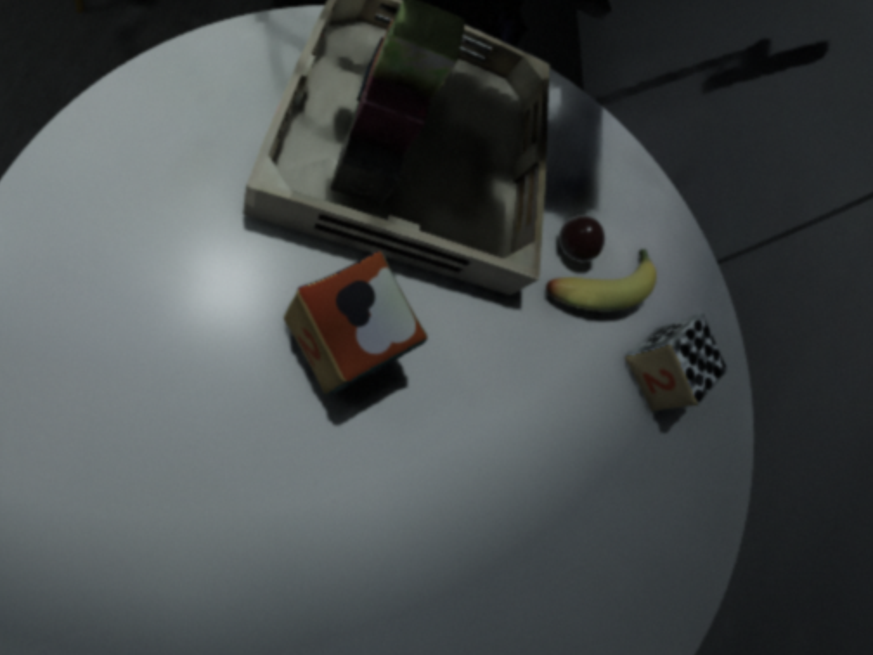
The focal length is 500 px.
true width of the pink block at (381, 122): 5.7 cm
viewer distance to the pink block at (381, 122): 39.7 cm
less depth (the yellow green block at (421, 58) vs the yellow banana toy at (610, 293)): the yellow green block
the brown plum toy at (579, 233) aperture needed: 5.0 cm
